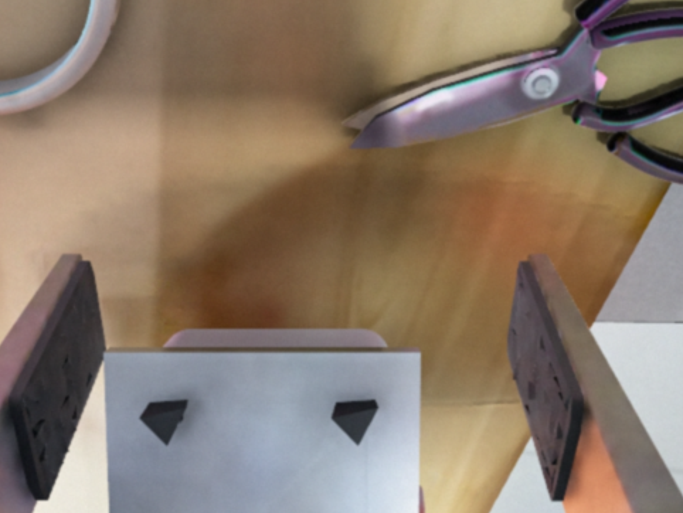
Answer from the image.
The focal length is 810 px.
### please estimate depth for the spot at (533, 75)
Approximately 0.226 metres.

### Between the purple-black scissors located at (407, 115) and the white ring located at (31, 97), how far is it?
Approximately 0.106 metres.

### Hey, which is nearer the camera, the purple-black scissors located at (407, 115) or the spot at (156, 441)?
The spot at (156, 441).

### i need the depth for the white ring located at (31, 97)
Approximately 0.226 metres.

